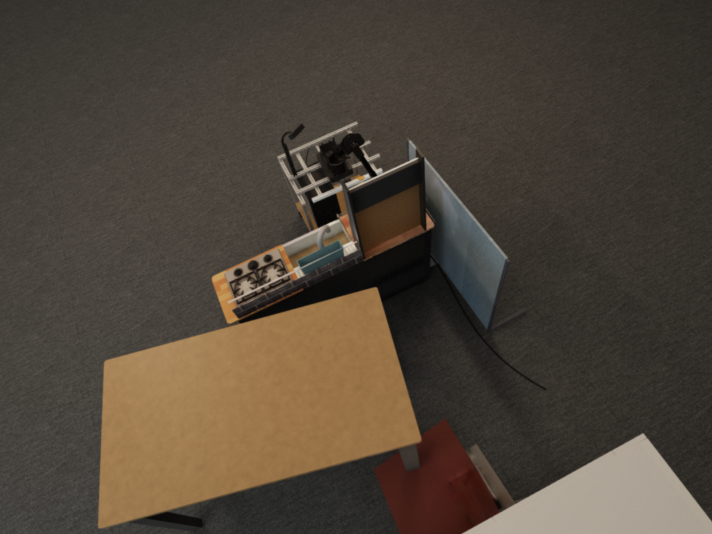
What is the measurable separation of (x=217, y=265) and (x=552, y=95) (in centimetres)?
252.7

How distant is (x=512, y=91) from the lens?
357.1cm

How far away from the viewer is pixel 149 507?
1804 millimetres

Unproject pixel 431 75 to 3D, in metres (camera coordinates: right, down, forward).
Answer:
(0.563, -1.423, 3.767)

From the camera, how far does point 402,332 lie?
2776 mm

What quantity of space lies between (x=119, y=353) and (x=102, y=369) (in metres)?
0.12

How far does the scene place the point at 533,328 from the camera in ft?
8.82

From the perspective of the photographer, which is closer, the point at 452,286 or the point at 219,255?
the point at 452,286

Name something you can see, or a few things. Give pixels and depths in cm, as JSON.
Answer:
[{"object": "teal bin", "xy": [309, 257], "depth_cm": 231.7}]

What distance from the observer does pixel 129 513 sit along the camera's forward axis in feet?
5.91

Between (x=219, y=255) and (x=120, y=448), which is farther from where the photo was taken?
(x=219, y=255)

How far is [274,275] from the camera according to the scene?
95.45 inches

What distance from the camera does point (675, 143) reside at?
3.16 meters

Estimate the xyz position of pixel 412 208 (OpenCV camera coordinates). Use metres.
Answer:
(0.259, -0.271, 2.336)

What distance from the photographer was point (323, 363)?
6.515ft

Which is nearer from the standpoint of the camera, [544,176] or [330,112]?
[544,176]

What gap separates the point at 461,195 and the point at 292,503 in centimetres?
199.5

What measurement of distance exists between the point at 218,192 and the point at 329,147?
1.16 meters
